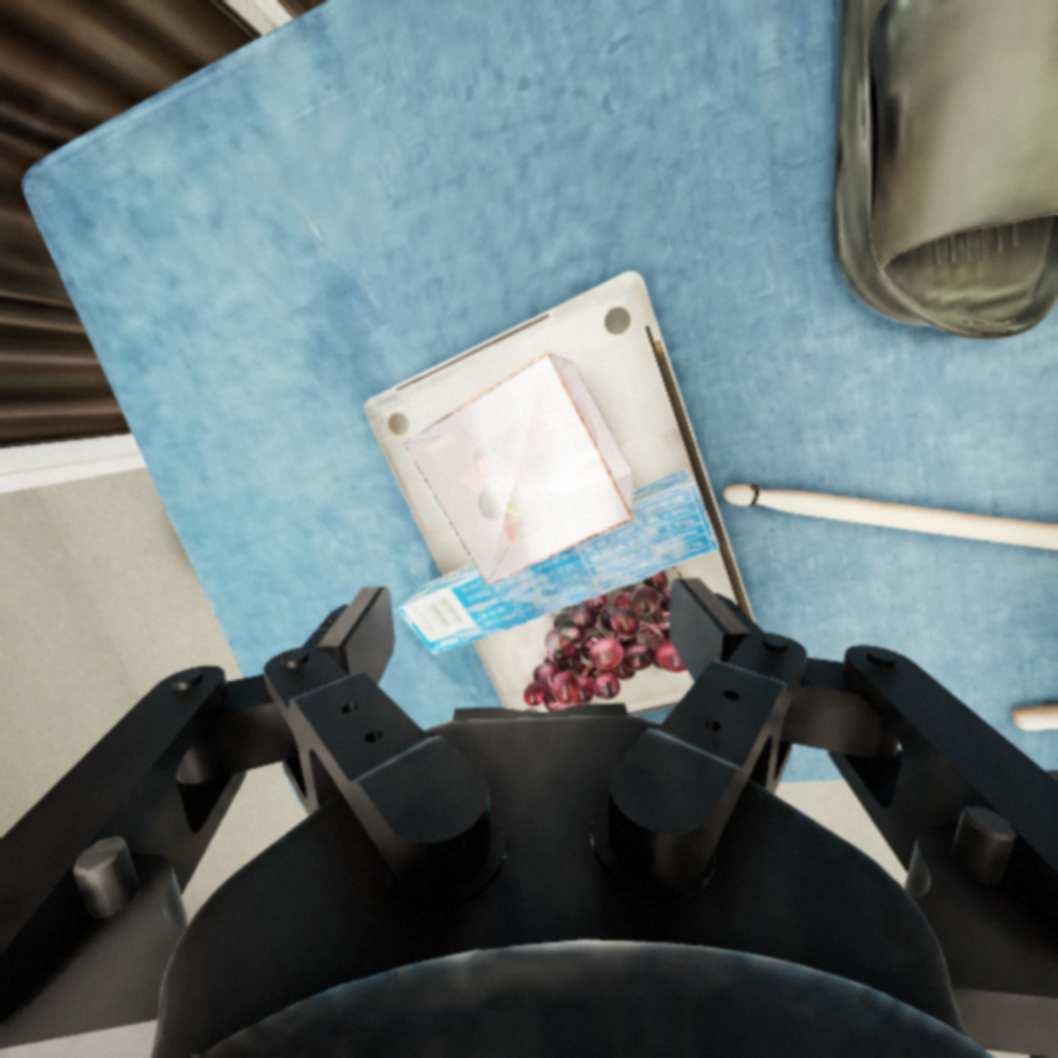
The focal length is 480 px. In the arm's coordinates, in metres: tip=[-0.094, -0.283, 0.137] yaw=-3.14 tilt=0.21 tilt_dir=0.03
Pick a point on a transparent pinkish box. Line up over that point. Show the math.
Transparent pinkish box: at (557, 457)
Where the gripper would land: (562, 531)
Error right in the image: about -0.002 m
Error up in the image: about 0.035 m
Image right, in the arm's axes = (cos(yaw), sin(yaw)) = (cos(-3.14), sin(-3.14)) = (-1.000, -0.002)
Image up, in the arm's axes = (-sin(yaw), cos(yaw)) = (0.002, -1.000)
Move = error right * image right + error up * image up = -0.002 * (-1.000, -0.002) + 0.035 * (0.002, -1.000) = (0.002, -0.035) m
Goal = tip + move = (-0.094, -0.283) + (0.002, -0.035) = (-0.092, -0.318) m
Distance to move = sqrt(0.002^2 + (-0.035)^2) = 0.035 m
Lined up already (within 0.02 m)? 0.035 >= 0.02, so no
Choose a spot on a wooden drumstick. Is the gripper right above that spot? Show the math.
Wooden drumstick: at (1038, 531)
Where the gripper would land: (562, 531)
Error right in the image: about 0.271 m
Error up in the image: about -0.023 m
Image right, in the arm's axes = (cos(yaw), sin(yaw)) = (cos(-3.14), sin(-3.14)) = (-1.000, -0.002)
Image up, in the arm's axes = (-sin(yaw), cos(yaw)) = (0.002, -1.000)
Move = error right * image right + error up * image up = 0.271 * (-1.000, -0.002) + (-0.023) * (0.002, -1.000) = (-0.271, 0.022) m
Goal = tip + move = (-0.094, -0.283) + (-0.271, 0.022) = (-0.365, -0.261) m
Distance to move = sqrt((-0.271)^2 + 0.022^2) = 0.272 m
Lined up (within 0.02 m)? 0.272 >= 0.02, so no
